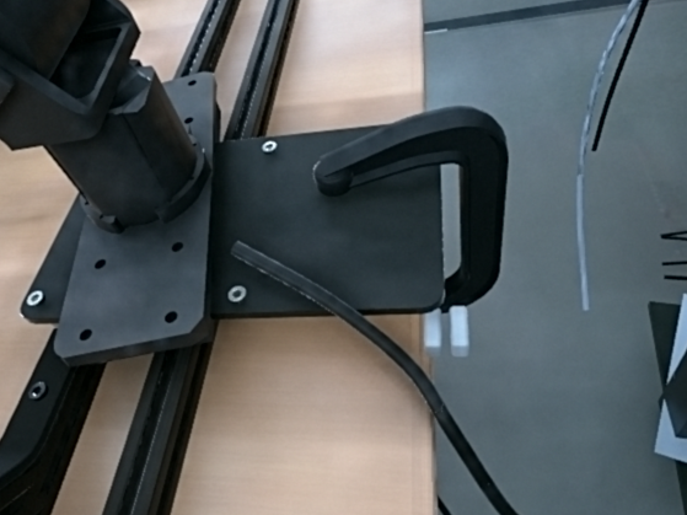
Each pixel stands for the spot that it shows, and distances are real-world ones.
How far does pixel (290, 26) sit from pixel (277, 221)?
23.6 cm
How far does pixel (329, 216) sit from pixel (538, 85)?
161.1 cm
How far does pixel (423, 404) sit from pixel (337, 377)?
4.0 cm
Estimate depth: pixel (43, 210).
35.1 cm
